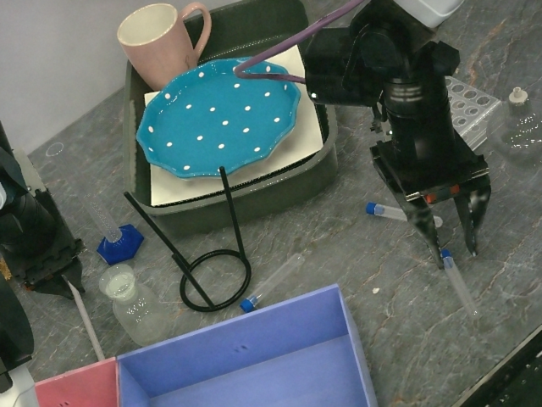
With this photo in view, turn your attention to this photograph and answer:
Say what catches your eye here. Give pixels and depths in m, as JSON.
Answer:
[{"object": "thin translucent rod", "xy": [75, 294], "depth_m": 1.073}, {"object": "blue capped test tube", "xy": [470, 303], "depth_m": 0.894}, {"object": "clear graduated cylinder", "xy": [126, 243], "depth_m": 1.099}, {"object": "black burner tripod", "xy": [235, 225], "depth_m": 0.999}, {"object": "blue scalloped plate", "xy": [226, 118], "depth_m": 1.128}, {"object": "pink mug", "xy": [157, 60], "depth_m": 1.191}]

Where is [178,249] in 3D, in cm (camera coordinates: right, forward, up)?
(-10.6, 108.3, -5.3)

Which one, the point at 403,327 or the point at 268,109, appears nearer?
the point at 403,327

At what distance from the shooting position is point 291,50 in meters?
1.195

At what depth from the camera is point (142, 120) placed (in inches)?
44.67

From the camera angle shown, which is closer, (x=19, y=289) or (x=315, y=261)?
(x=315, y=261)

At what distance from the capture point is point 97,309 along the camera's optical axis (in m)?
1.061

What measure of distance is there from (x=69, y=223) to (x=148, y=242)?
0.128m

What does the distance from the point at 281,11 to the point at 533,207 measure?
1.531 ft

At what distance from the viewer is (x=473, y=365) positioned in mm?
863

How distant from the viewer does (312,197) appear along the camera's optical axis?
41.72 inches

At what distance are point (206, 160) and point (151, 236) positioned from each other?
0.112 meters

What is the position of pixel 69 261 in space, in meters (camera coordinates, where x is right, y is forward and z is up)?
(-0.212, 0.994, -0.061)

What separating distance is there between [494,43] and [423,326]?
40.8 centimetres

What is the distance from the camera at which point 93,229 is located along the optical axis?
115.2 cm

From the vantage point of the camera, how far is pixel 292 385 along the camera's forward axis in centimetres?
90.9

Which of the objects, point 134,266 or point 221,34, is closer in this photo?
point 134,266

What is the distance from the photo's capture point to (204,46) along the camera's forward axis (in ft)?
4.103
